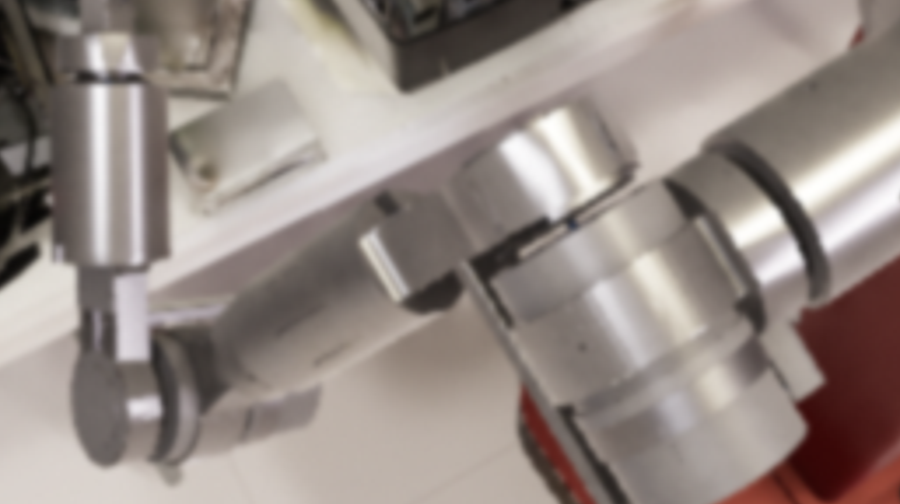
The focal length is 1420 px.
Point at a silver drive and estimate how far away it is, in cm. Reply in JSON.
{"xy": [271, 145], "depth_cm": 105.3}
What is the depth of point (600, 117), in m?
0.541
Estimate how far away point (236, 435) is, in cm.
74.8
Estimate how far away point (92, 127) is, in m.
0.701
